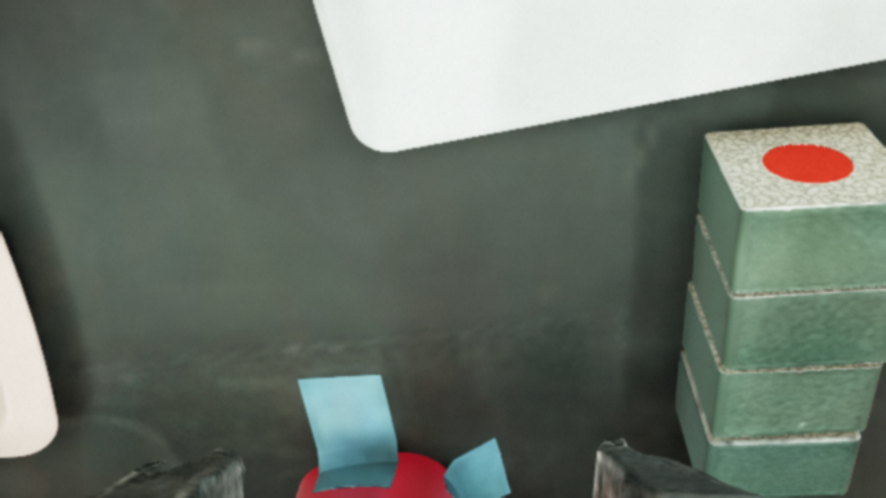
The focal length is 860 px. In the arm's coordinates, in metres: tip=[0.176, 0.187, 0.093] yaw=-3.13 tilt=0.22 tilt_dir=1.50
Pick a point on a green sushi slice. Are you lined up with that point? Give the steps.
Green sushi slice: at (802, 186)
Going straight down, the gripper lands at: (435, 162)
Error right in the picture ≈ 0.077 m
Error up in the picture ≈ 0.010 m (measured parallel to the ground, though from here the point appears below the landing spot)
Picture right, in the arm's axes = (cos(yaw), sin(yaw)) = (cos(-3.13), sin(-3.13)) = (-1.000, -0.012)
Picture up, in the arm's axes = (-sin(yaw), cos(yaw)) = (0.012, -1.000)
Move = error right * picture right + error up * picture up = 0.077 * (-1.000, -0.012) + 0.010 * (0.012, -1.000) = (-0.077, -0.011) m
New position = tip + move = (0.176, 0.187) + (-0.077, -0.011) = (0.099, 0.176) m
Distance to move = sqrt((-0.077)^2 + (-0.011)^2) = 0.078 m
Lined up (within 0.02 m)? 0.078 >= 0.02, so no
